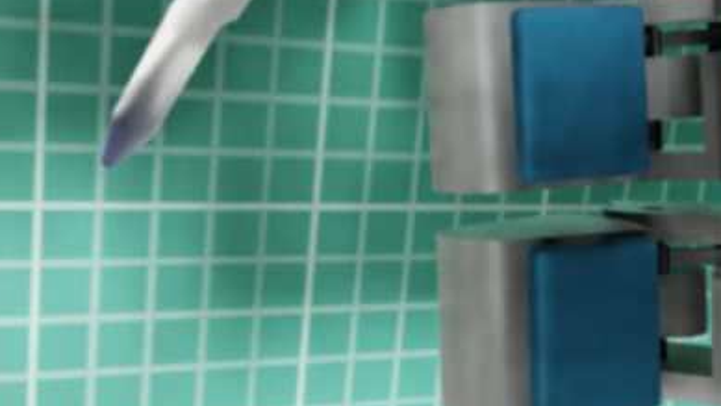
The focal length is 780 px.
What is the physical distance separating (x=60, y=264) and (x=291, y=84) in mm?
51

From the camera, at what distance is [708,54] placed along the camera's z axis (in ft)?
0.366

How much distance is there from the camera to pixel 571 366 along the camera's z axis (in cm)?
10.2

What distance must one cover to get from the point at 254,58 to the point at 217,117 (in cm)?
1.2

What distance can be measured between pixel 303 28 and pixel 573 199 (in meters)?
0.069

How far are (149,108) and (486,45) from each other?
0.155 ft

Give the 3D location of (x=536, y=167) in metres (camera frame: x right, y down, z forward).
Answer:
(0.022, -0.005, 0.100)

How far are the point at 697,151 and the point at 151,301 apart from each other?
0.090 meters

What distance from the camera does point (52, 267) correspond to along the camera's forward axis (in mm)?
128

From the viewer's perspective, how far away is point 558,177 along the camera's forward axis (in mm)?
102

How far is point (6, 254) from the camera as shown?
0.124 metres

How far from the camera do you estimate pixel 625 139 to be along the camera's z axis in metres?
0.105

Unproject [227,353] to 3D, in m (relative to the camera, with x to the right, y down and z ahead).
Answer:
(-0.025, 0.028, 0.144)

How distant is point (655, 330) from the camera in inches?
4.20

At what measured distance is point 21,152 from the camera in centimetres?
12.2

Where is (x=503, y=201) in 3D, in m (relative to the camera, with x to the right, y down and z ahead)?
(0.028, -0.001, 0.161)

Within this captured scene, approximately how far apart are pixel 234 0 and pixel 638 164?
0.058 meters

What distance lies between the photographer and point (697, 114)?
0.386 ft
